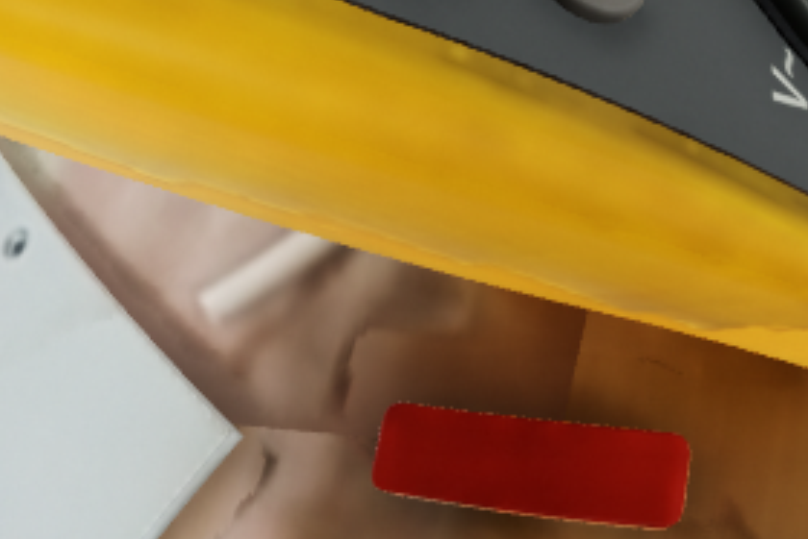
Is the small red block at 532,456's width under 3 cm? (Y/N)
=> Y.
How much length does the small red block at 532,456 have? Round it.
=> 5 cm.
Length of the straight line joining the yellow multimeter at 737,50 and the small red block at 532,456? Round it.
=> 8 cm.
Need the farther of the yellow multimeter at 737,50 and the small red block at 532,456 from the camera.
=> The small red block.
